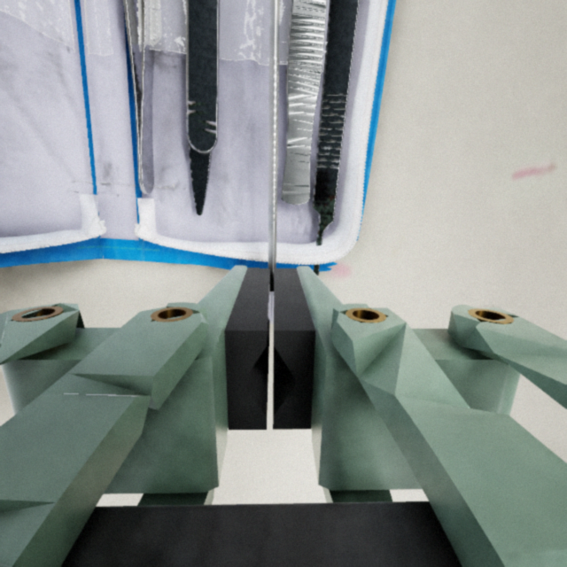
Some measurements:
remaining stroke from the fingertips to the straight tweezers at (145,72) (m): 0.011
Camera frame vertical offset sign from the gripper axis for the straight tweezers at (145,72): up
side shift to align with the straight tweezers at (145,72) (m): 0.038 to the left
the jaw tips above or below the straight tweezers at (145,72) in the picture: below
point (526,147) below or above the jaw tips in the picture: above
